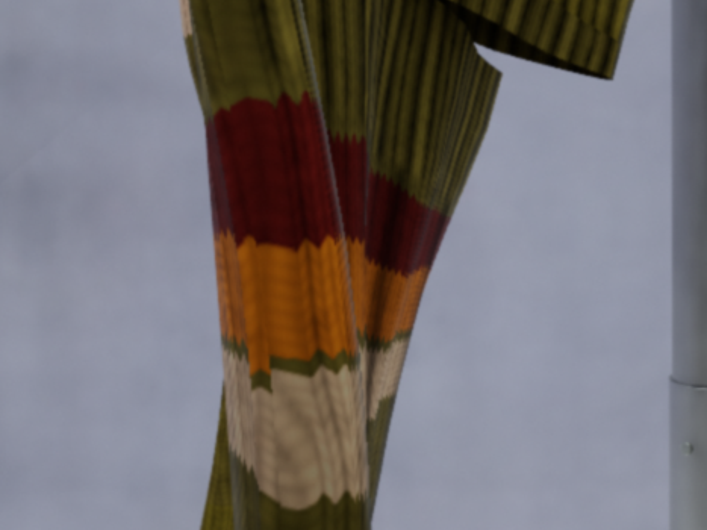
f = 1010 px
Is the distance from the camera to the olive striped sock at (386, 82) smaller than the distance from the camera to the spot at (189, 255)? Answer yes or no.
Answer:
yes
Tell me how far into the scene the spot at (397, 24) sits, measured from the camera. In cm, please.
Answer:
Depth: 8.8 centimeters.
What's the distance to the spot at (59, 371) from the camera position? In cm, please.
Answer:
About 55.2 centimeters.
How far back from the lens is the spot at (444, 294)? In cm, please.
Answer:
Approximately 60.9 centimeters.
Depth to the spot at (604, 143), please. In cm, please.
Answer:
I'd say 62.3 centimeters.
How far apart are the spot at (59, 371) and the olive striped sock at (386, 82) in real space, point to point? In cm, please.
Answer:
Around 49.7 centimeters.
